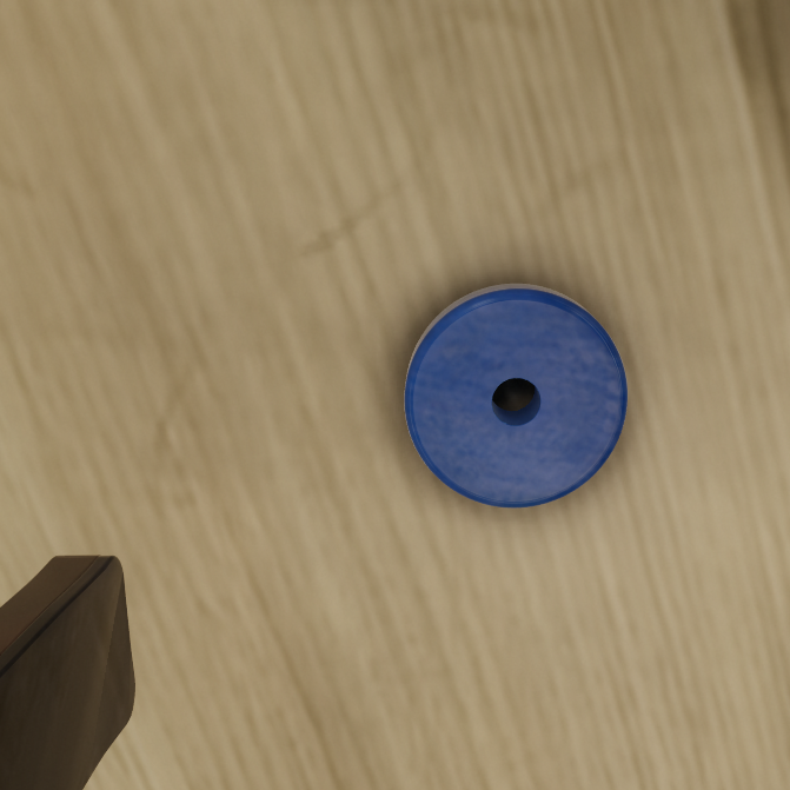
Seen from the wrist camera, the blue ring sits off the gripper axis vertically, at 1.8 centimetres up.
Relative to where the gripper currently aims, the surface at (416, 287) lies 0.9 centimetres left and 3.4 centimetres up.
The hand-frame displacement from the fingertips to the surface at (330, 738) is 2.7 centimetres left, 5.4 centimetres down and 4.6 centimetres forward.
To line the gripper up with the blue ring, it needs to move 2.0 centimetres right.
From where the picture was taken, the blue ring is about 16.2 centimetres away.
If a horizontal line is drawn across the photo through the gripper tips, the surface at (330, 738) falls below it.
